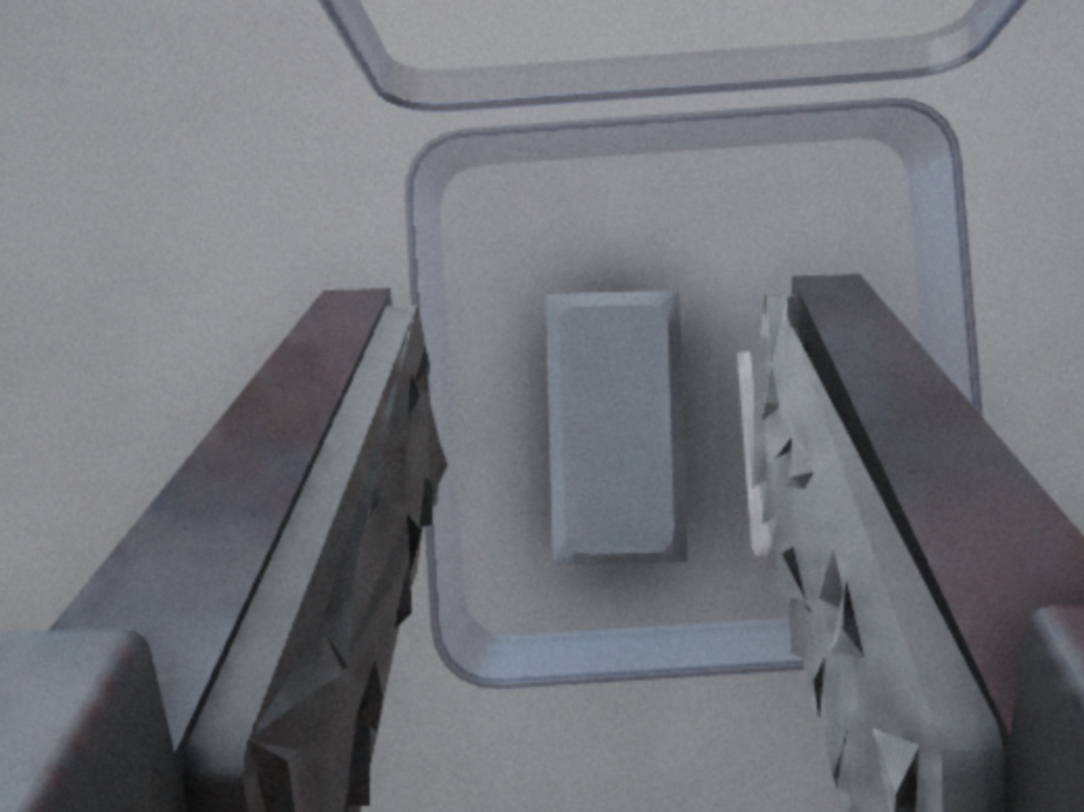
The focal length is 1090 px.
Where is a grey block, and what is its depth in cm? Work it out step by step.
Location: (596, 376)
Endpoints: (612, 292), (620, 563)
Size in the image = √((620 − 612)² + (563 − 292)²) = 271 px
Real size ≈ 2.8 cm
Depth = focal length × real size ÷ size in the image = 1090 × 2.8 ÷ 271 = 11.3 cm
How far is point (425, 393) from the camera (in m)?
0.070
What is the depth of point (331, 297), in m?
0.070
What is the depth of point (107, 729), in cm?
3.0
